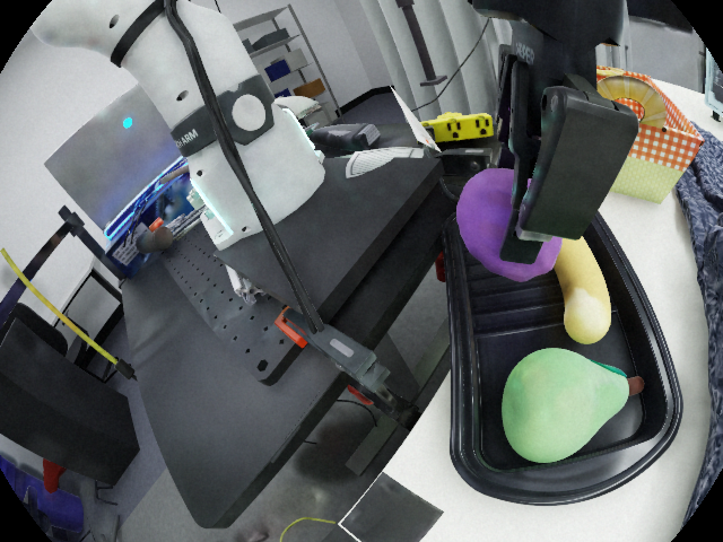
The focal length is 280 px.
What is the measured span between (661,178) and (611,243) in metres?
0.13

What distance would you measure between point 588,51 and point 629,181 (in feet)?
0.84

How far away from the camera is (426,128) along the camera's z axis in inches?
12.84

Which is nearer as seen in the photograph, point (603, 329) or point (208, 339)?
point (603, 329)

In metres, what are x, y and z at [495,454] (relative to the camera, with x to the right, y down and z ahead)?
(0.082, 0.112, 0.135)

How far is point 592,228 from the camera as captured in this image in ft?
0.61

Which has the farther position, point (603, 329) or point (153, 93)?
point (153, 93)

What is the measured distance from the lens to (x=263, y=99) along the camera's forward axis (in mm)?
228

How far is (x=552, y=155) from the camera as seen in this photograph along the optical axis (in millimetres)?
66

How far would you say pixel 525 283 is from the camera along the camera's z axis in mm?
204

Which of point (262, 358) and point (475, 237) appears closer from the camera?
point (475, 237)

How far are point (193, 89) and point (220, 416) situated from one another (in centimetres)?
28.5

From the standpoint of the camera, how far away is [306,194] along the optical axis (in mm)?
284

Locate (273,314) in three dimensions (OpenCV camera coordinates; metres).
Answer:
(-0.078, 0.039, 0.242)

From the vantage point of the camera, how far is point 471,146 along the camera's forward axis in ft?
1.12

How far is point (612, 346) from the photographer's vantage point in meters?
0.14

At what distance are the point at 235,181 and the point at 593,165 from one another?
0.27 meters
